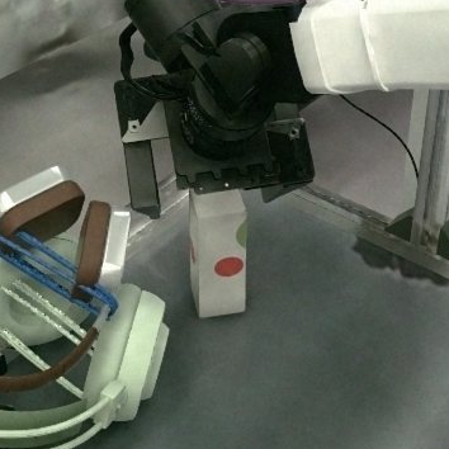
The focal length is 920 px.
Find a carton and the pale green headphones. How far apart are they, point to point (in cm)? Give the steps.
Carton: at (225, 225), depth ≈ 78.9 cm
Pale green headphones: at (124, 386), depth ≈ 68.4 cm
Offset in the image plane ≈ 12.8 cm
Depth offset = 78.9 - 68.4 = 10.5 cm
Straight-line distance = √(offset in the image plane² + depth offset²) = √(12.8² + 10.5²) = 16.6 cm
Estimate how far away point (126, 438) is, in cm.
72.6
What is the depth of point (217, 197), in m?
0.80
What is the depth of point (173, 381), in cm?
77.6
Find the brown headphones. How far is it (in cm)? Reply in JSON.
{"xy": [56, 192], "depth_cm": 69.2}
